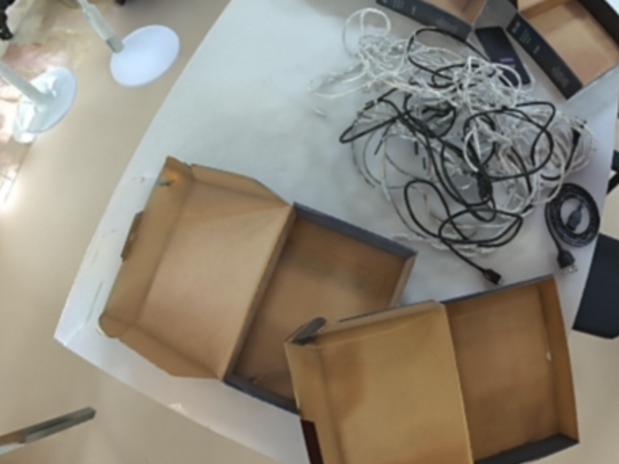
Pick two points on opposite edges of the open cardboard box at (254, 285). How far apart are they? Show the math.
Physical span: about 33.4 cm
Edges: (214, 378), (291, 203)
Span in the image = sqrt((291 - 214)^2 + (378 - 203)^2) = 191 px
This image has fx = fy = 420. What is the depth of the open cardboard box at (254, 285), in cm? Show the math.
Distance = focal length * physical span / span in the image = 420 * 33.4 / 191 = 73.4 cm
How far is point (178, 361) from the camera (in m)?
0.703
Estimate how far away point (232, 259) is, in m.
0.737
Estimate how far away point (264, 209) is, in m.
0.735
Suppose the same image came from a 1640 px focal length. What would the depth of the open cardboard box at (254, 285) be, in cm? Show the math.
Distance = focal length * physical span / span in the image = 1640 * 33.4 / 191 = 286.8 cm
